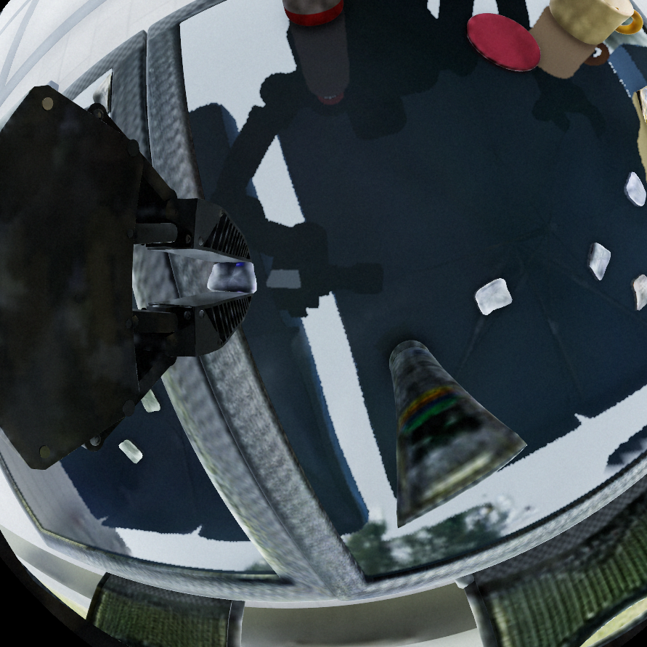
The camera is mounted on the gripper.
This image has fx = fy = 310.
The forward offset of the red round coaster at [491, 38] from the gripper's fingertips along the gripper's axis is 7.6 centimeters.
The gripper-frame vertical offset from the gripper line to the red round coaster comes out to 25.1 centimeters up.
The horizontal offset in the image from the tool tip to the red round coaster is 20.9 centimeters right.
